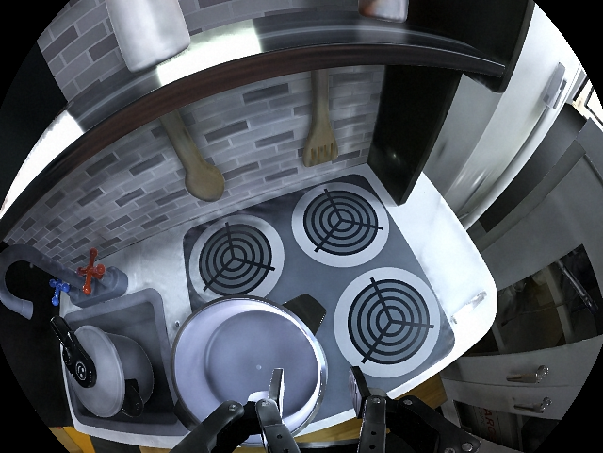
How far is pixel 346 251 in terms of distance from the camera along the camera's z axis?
0.789ft

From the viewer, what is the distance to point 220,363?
184mm

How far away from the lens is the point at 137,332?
0.260 meters

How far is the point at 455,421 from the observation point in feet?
1.818

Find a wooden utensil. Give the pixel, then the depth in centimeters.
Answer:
(323, 139), 23.4 centimeters

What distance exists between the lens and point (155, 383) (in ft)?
0.727

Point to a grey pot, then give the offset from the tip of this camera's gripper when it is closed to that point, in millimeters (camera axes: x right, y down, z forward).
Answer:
(139, 363), offset (-231, 74, 65)

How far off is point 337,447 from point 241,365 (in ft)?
0.474

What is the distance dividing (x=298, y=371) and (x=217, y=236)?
179mm

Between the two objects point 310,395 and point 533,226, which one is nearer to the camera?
point 310,395

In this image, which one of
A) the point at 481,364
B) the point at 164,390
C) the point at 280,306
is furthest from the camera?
the point at 481,364

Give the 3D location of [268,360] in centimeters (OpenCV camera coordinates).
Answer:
(-3.2, 12.7, 18.5)

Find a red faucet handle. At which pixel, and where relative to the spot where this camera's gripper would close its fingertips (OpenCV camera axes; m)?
[92, 271], offset (-0.259, -0.059, 0.037)

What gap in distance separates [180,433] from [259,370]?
0.424 ft

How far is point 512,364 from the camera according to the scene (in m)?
0.322

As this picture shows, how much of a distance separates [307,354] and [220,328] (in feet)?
0.297

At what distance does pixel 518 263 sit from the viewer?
0.321 meters

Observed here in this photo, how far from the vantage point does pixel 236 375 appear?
0.583ft

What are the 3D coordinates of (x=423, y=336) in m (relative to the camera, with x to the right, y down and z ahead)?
(0.125, 0.113, 0.186)

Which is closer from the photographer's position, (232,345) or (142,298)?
(232,345)
